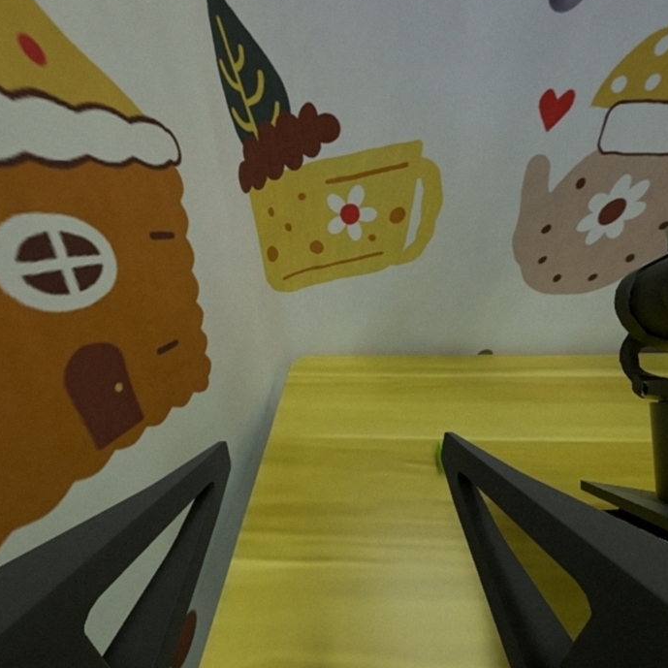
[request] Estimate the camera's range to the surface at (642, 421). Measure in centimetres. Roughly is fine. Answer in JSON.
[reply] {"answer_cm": 37}
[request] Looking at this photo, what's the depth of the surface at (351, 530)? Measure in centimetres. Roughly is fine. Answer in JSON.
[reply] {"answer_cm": 26}
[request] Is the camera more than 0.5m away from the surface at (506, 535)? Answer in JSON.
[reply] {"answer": false}
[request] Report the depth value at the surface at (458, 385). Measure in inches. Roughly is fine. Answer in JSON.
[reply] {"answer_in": 17}
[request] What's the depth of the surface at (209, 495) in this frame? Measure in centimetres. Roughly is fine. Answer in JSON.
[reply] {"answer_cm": 9}
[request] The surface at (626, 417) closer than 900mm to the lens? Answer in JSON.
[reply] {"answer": true}
